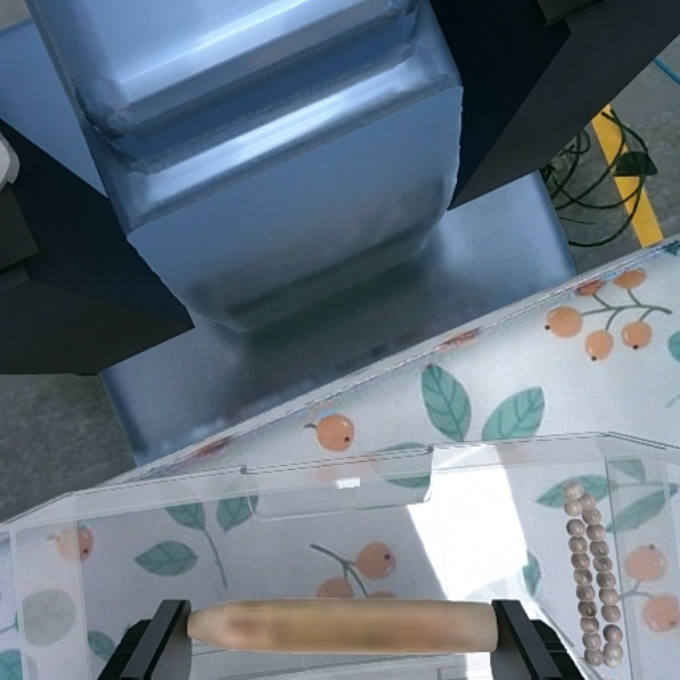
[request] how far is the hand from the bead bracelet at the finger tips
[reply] The gap between the jaw tips and the bead bracelet is about 4.2 inches.
